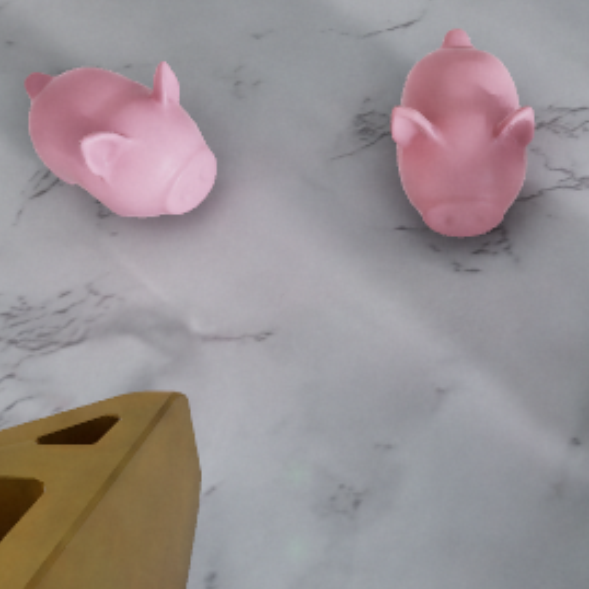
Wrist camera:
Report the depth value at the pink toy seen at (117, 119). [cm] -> 22.0cm.
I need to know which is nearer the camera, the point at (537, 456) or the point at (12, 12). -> The point at (537, 456).
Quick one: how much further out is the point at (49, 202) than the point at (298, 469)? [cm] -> 4.9cm.
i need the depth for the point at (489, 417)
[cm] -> 19.6cm.
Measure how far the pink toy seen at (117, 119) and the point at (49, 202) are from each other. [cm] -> 3.7cm.
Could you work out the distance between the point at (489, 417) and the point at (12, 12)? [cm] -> 19.3cm.
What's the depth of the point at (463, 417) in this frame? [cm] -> 19.7cm.
